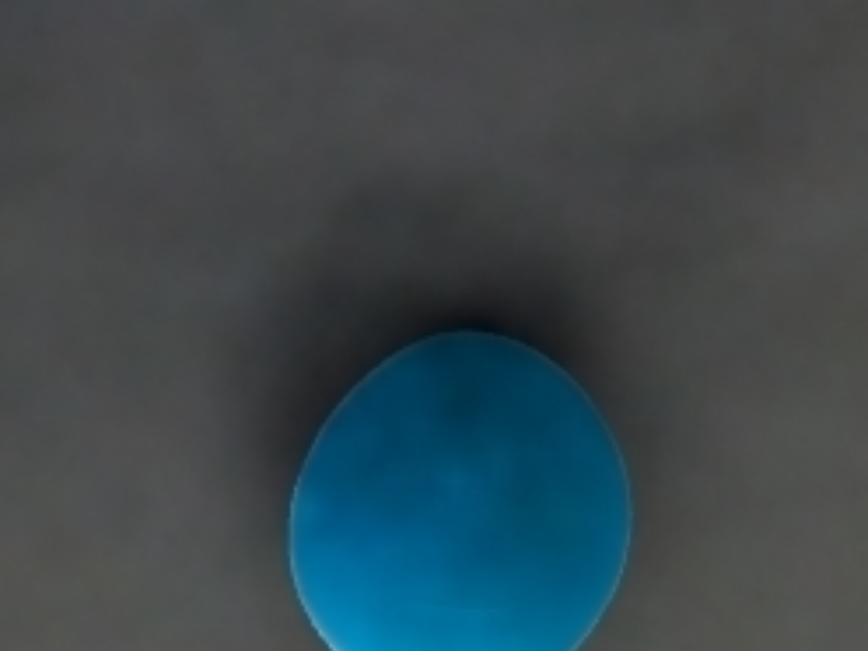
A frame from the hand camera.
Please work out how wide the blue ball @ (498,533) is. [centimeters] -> Approx. 3 centimeters.
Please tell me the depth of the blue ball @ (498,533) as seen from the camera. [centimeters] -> Approx. 12 centimeters.
